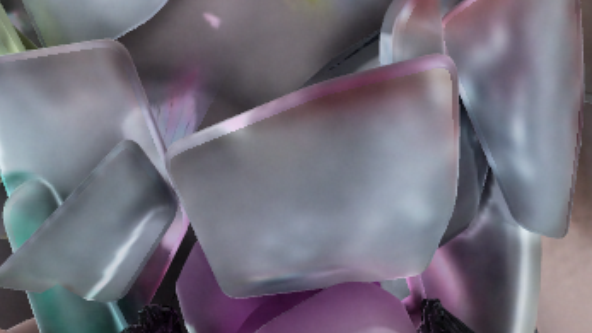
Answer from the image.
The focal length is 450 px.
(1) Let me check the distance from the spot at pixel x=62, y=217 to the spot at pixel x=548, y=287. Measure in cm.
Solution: 15.1
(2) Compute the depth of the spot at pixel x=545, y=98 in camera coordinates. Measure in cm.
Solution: 7.4
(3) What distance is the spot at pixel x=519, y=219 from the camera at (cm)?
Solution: 8.6
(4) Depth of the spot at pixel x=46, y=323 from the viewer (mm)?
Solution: 89
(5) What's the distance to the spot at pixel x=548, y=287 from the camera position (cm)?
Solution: 15.4
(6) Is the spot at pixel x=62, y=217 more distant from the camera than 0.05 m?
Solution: Yes
